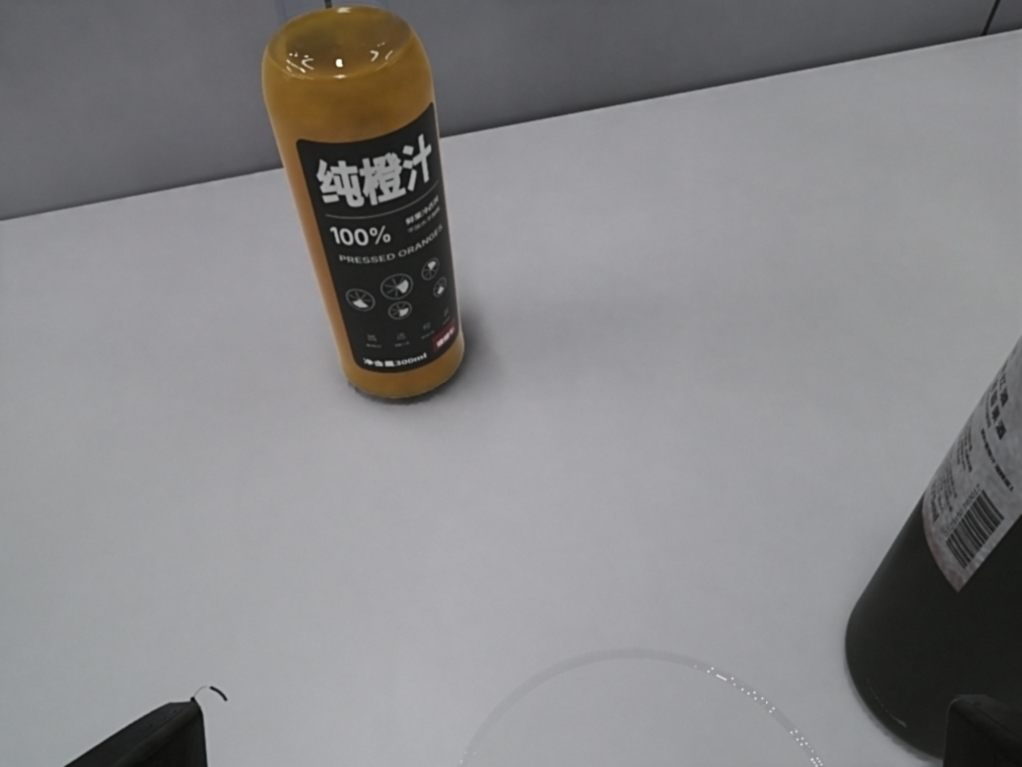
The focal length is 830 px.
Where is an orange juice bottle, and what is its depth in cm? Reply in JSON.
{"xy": [355, 193], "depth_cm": 26.3}
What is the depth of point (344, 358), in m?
0.34
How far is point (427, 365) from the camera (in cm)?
33.1
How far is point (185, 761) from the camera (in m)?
0.11
